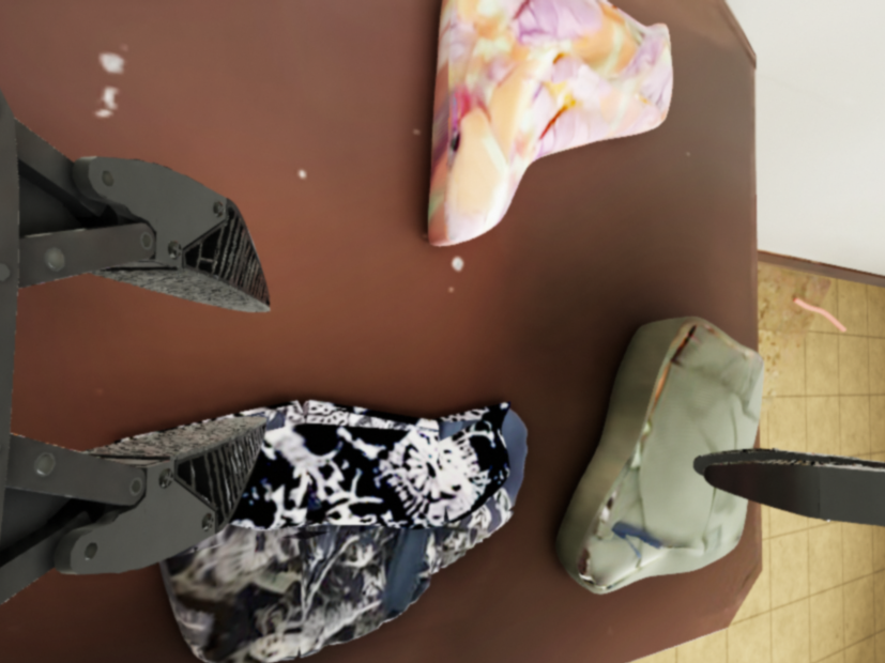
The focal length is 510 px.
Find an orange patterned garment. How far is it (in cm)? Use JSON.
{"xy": [551, 92], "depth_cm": 43.7}
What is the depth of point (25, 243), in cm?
8.7
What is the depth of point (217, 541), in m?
0.34
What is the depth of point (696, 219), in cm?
61.7
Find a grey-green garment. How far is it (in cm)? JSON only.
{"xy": [662, 374], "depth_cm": 48.6}
